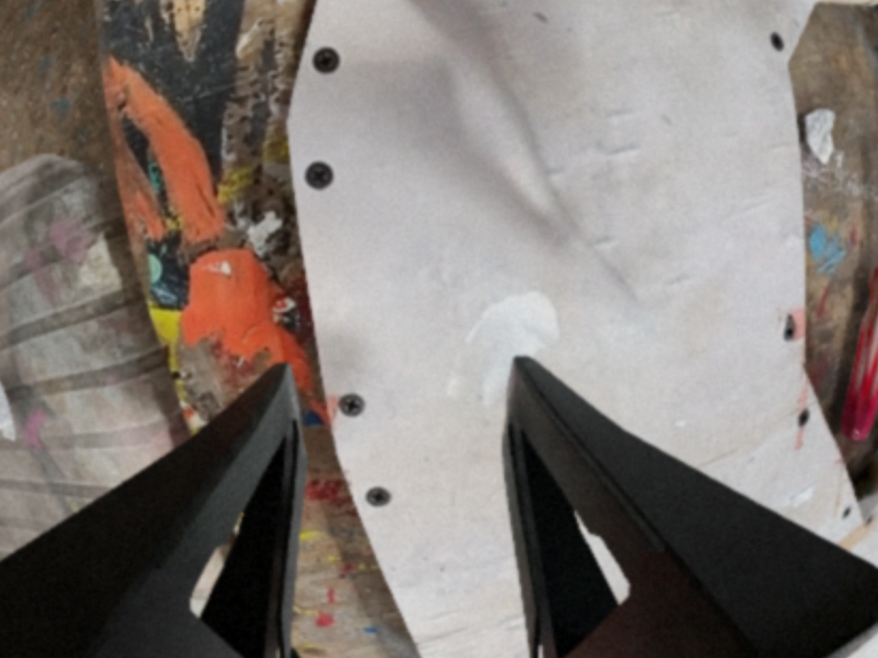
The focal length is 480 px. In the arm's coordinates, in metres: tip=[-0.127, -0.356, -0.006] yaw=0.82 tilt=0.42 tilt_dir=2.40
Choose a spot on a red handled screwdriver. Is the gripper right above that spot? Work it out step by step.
Red handled screwdriver: pixel (857, 400)
Where the gripper would land: (397, 333)
Offset right in the picture ~ 0.248 m
Offset up in the picture ~ -0.061 m
Picture right, in the arm's axes = (cos(yaw), sin(yaw)) = (cos(0.82), sin(0.82)) = (0.682, 0.731)
Picture up, in the arm's axes = (-sin(yaw), cos(yaw)) = (-0.731, 0.682)
Move = offset right * picture right + offset up * picture up = 0.248 * (0.682, 0.731) + (-0.061) * (-0.731, 0.682) = (0.214, 0.140) m
Target = tip + move = (-0.127, -0.356) + (0.214, 0.140) = (0.087, -0.216) m
Length of the move = sqrt(0.214**2 + 0.140**2) = 0.256 m
Lined up (within 0.02 m)? 0.256 >= 0.02, so no
